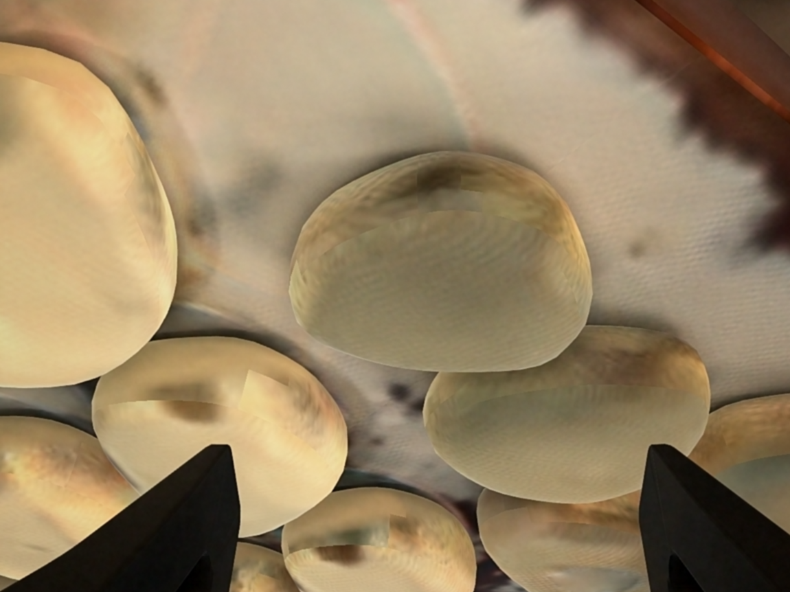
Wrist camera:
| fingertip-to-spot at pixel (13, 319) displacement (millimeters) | left by 65, up by 16 and forward by 18 |
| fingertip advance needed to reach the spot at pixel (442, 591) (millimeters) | 54 |
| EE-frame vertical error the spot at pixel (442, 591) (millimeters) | down by 89 |
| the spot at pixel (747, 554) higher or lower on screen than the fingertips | lower |
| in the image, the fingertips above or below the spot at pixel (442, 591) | above |
